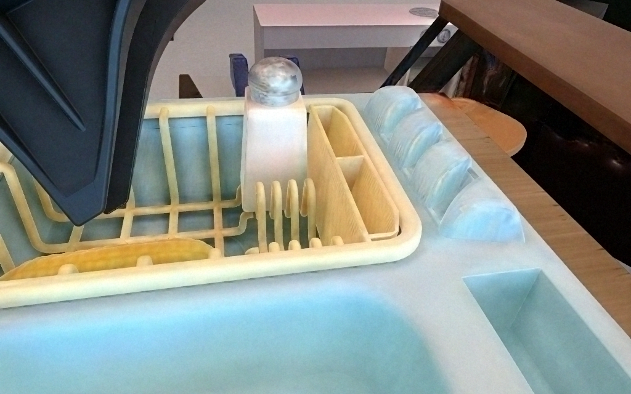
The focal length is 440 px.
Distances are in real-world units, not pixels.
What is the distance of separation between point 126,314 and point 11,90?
0.089 m

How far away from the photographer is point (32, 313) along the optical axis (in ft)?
0.462

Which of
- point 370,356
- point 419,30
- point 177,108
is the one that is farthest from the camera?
point 419,30

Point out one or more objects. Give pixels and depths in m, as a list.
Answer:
- yellow dish rack [346, 185]: 0.194 m

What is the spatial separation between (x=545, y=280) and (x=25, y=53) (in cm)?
20.2

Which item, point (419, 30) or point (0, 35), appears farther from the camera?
point (419, 30)

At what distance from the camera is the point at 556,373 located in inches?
6.49

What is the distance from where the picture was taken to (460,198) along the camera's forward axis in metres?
0.176

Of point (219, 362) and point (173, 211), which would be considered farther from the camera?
point (173, 211)

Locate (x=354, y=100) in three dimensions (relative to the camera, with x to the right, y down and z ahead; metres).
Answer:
(0.025, -0.062, 0.280)

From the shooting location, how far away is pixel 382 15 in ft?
6.382

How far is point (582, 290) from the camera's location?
0.162m

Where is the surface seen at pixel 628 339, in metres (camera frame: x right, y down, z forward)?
(0.103, 0.047, 0.146)

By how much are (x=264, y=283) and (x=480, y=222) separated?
89 millimetres

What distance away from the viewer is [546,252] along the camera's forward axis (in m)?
0.177

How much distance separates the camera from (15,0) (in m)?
0.149

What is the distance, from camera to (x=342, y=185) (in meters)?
0.195

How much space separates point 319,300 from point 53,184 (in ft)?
0.348
